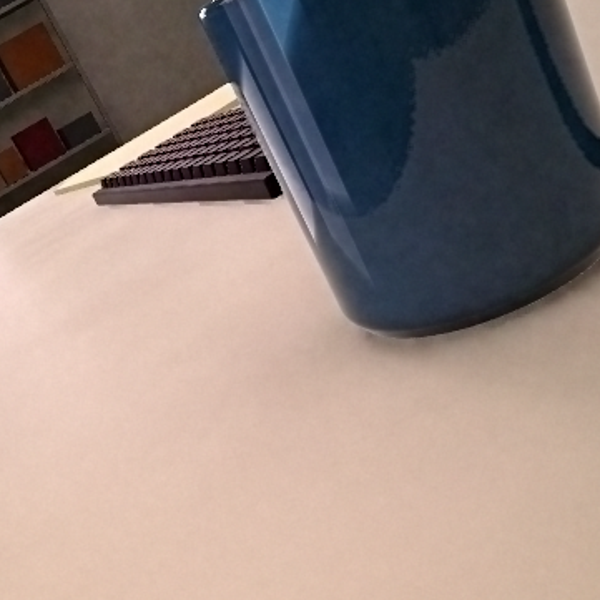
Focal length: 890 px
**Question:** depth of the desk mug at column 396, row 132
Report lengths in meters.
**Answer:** 0.204 metres

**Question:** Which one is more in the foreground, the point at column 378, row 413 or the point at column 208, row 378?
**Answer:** The point at column 378, row 413

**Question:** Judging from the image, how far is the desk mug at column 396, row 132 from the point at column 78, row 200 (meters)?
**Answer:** 0.735 metres

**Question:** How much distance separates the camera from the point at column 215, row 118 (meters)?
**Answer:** 0.745 metres

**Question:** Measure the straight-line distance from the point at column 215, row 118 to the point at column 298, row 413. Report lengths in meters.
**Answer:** 0.554 metres

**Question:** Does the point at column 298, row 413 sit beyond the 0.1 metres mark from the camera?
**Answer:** Yes

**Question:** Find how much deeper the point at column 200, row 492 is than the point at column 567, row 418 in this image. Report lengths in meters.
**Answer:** 0.037 metres

